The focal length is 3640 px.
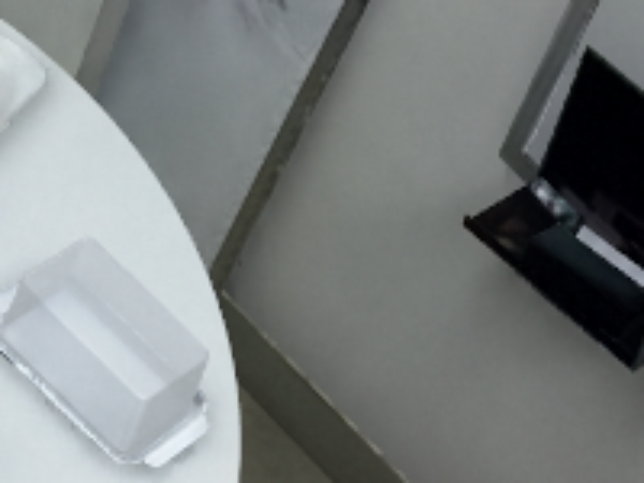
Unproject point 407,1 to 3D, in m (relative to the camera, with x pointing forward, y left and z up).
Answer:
(3.235, -0.076, 0.213)

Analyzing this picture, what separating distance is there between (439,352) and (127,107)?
0.400 m

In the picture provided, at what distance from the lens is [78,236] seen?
9.128ft

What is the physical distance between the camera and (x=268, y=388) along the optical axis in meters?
3.626

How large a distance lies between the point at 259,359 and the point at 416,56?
480mm

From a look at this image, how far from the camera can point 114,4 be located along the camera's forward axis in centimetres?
334.9

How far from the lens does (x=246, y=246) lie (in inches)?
140.10

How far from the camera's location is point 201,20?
3.417 metres

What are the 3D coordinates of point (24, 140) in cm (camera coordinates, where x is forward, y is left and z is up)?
(282.6, 23.2, 7.9)

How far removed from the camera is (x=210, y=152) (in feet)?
11.436

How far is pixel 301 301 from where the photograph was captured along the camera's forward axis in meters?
3.533

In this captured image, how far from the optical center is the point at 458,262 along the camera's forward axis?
10.955 feet
